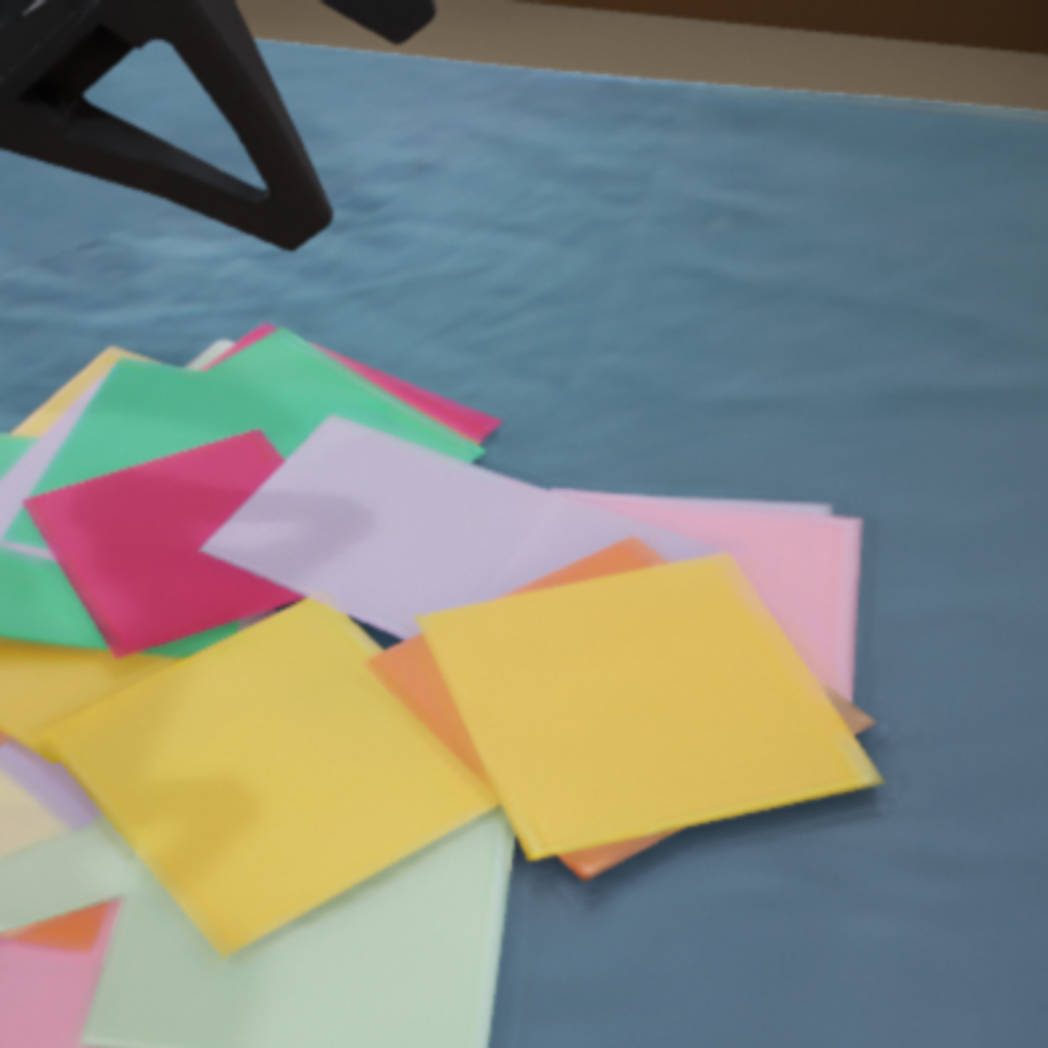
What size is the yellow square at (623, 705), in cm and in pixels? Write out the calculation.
Physical size ≈ 8.7 cm
Endpoints: (470, 739), (807, 665)
Size in the image = √((807 - 470)² + (739 - 665)²) = 345 px
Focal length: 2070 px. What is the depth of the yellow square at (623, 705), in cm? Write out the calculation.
Depth = focal length · physical size / size in the image = 2070 · 8.7 / 345 = 52.2 cm
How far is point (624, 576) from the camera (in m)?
0.54
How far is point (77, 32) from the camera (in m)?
0.43
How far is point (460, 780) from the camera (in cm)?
48.7
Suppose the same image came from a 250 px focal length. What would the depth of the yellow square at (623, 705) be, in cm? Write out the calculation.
Depth = focal length · physical size / size in the image = 250 · 8.7 / 345 = 6.3 cm
